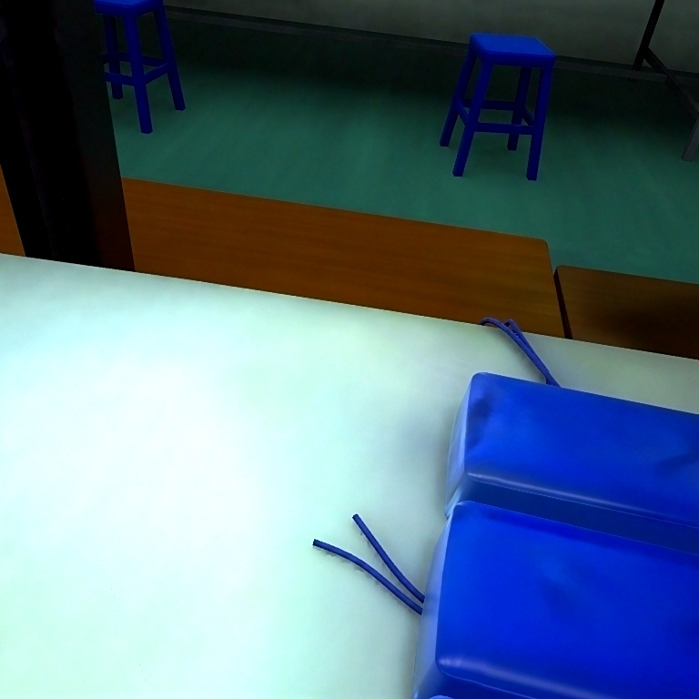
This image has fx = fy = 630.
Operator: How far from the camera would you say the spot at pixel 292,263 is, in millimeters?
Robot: 1048 mm.
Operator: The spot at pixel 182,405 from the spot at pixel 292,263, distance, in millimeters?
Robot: 736 mm.
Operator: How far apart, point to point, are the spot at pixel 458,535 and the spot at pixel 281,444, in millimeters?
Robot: 108 mm.
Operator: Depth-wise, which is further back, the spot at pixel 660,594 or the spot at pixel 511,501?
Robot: The spot at pixel 511,501.
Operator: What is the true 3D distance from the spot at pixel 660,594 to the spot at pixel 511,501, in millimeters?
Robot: 64 mm.
